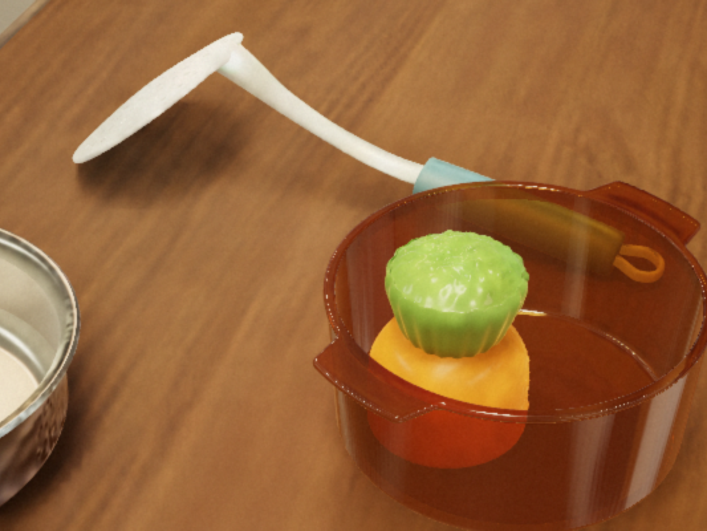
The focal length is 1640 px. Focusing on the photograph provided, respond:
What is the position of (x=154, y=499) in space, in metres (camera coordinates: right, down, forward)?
(-0.044, 0.052, 0.361)

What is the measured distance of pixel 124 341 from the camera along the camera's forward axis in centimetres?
40.6

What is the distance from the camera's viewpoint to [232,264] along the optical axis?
0.432 meters

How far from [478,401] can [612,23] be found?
0.225 m

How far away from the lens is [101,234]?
442 mm

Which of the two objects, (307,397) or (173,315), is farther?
(173,315)

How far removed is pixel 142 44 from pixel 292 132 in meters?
0.072

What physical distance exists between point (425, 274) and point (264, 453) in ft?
0.196

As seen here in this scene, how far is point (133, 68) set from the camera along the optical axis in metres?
0.515

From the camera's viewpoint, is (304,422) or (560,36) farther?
(560,36)

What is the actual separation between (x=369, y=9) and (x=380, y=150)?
0.384 ft

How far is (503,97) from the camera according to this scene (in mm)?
502

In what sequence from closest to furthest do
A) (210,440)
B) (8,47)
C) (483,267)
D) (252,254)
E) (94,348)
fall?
(483,267)
(210,440)
(94,348)
(252,254)
(8,47)

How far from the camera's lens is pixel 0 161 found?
47.1 centimetres

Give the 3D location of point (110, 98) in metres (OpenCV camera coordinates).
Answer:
(-0.074, -0.051, 0.499)

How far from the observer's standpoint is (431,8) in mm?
548

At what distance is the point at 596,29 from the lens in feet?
1.762
